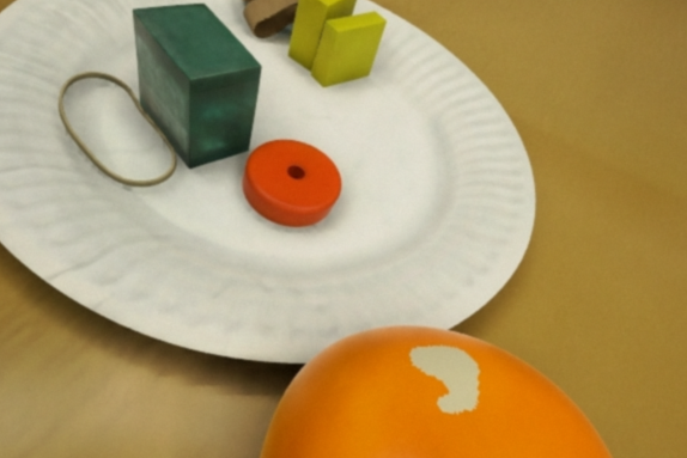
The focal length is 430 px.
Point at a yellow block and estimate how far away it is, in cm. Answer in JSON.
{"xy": [341, 38], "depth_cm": 19.1}
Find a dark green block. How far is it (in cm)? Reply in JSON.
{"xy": [186, 41], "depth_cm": 14.0}
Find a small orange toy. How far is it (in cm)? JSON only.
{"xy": [269, 175], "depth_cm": 15.4}
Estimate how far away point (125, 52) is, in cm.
19.0
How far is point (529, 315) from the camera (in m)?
0.167
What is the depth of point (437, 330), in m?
0.097
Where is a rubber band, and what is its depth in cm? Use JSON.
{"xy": [67, 124], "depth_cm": 15.3}
